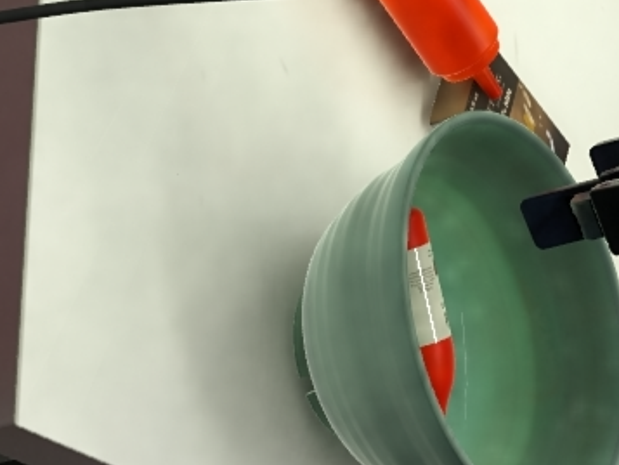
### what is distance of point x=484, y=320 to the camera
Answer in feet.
Around 4.5 feet.

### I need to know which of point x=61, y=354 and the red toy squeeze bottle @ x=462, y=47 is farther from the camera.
The red toy squeeze bottle @ x=462, y=47.

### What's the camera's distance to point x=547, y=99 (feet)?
Around 5.0 feet.

